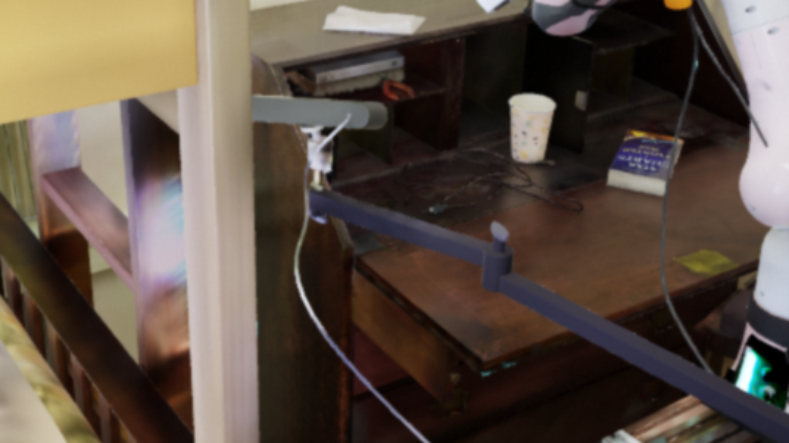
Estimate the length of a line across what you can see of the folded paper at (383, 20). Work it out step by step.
Real size ≈ 17.2 cm
Edge pixels: (326, 17), (420, 23)
Size in pixels = sqrt((420 - 326)^2 + (23 - 17)^2) = 94 px
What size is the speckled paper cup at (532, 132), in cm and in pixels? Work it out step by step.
Real size ≈ 13.0 cm
Edge pixels: (532, 94), (532, 161)
Size in pixels = 161 - 94 = 67 px
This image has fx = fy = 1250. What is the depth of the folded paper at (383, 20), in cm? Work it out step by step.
Depth = focal length * real size / size in pixels = 1250 * 17.2 / 94 = 228.7 cm
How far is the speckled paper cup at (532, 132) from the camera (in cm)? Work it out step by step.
Depth = focal length * real size / size in pixels = 1250 * 13.0 / 67 = 242.5 cm
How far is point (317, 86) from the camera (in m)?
2.308
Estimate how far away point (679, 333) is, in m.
2.599
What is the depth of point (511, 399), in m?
2.374
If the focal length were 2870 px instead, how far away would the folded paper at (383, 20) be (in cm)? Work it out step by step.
Depth = focal length * real size / size in pixels = 2870 * 17.2 / 94 = 525.1 cm
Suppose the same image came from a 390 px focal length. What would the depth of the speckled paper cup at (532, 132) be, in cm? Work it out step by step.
Depth = focal length * real size / size in pixels = 390 * 13.0 / 67 = 75.7 cm
